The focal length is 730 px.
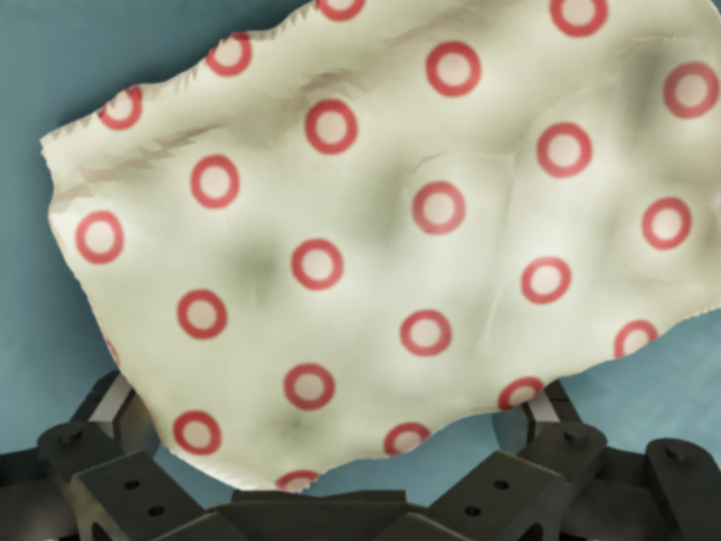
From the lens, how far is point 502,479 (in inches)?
4.87

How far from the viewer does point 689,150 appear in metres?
0.15

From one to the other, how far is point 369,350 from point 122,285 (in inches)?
2.12

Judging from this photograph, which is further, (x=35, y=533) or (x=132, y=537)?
(x=35, y=533)

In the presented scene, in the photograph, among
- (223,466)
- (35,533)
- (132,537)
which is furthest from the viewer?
(223,466)

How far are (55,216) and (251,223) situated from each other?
0.04 meters

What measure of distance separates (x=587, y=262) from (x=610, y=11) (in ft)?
0.16

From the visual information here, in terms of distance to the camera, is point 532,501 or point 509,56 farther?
point 509,56

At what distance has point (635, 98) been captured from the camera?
14.4cm

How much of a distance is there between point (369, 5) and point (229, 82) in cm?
3.4

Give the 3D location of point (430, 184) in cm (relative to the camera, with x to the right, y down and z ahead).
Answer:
(1.4, -1.7, 14.6)

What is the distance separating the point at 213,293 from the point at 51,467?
0.148ft

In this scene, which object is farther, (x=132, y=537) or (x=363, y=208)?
(x=363, y=208)

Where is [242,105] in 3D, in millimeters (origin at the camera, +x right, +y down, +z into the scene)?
(-25, -36, 158)

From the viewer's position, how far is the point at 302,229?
148 mm

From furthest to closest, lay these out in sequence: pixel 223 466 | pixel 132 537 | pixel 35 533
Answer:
1. pixel 223 466
2. pixel 35 533
3. pixel 132 537

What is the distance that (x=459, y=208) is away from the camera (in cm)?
14.7

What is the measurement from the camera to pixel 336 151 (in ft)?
0.49

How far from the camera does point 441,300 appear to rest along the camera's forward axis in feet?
0.49

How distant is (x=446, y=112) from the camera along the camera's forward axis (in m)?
0.15

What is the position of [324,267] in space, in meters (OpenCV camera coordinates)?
(-0.007, -0.001, 0.149)

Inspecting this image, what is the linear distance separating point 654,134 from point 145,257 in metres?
0.11

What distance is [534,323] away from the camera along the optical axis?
154 mm
